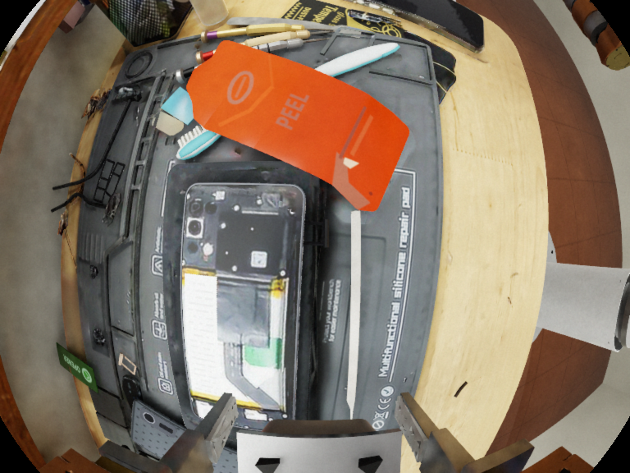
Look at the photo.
Would you say the disassembled smartphone at (225, 335) lies more than 0.3 m from where the camera is?
Answer: nope
I'm trying to figure out if pixel (293, 231) or pixel (520, 269) is closer to the camera. Which? Use a full sentence.
Answer: Looking at pixel (293, 231) and pixel (520, 269), the camera sits closer to pixel (293, 231).
Find the depth of the silver tweezers at (358, 267). Use a full sentence.
Answer: The silver tweezers at (358, 267) sit 0.152 m from the camera.
Along the viewing direction, how far away is pixel (326, 176)? Use a full sentence.
Answer: The distance from the camera to pixel (326, 176) is 0.145 m.
Work out how far pixel (372, 99) is from the camera's viewpoint. Use a full sentence.
Answer: In this image, the depth of pixel (372, 99) is roughly 0.149 m.
depth from camera for pixel (477, 175)
Use a full sentence.
Answer: The distance from the camera to pixel (477, 175) is 0.164 m.
depth from camera for pixel (130, 132)
Use a full sentence.
Answer: Judging by eye, pixel (130, 132) is 0.160 m from the camera.
